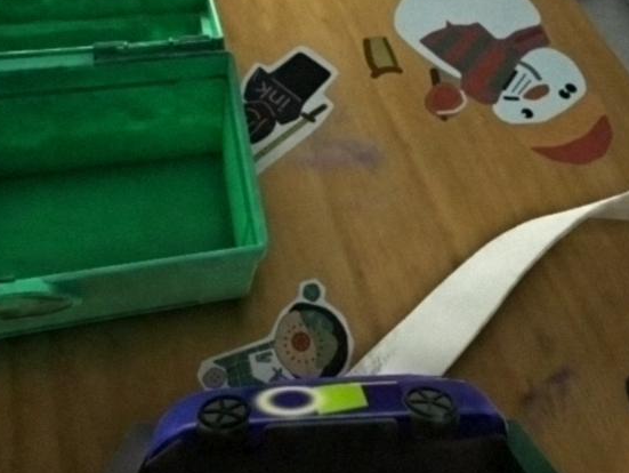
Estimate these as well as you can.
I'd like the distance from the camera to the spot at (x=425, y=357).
17.4cm.
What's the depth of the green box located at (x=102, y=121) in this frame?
16.6cm.
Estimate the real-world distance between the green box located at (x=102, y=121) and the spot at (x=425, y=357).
15.1cm.
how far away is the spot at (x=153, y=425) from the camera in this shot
8.8cm.
